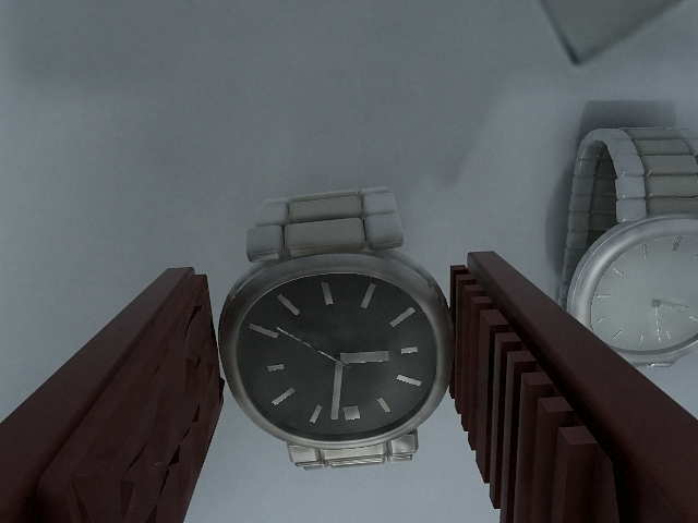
Of the two, the spot at pixel <314, 165> and the silver watch at <357, 320>, which one is farther back?
=> The more distant is the spot at pixel <314, 165>.
What's the camera's distance to the spot at pixel <34, 425>? (Unit: m)
=> Maybe 0.041 m.
Is the spot at pixel <651, 49> or the spot at pixel <19, 366> the nearer one?
=> It looks like the spot at pixel <651, 49> is nearer.
What distance is the spot at pixel <203, 166> from the camera at? (Unit: m)
=> Roughly 0.128 m from the viewpoint.
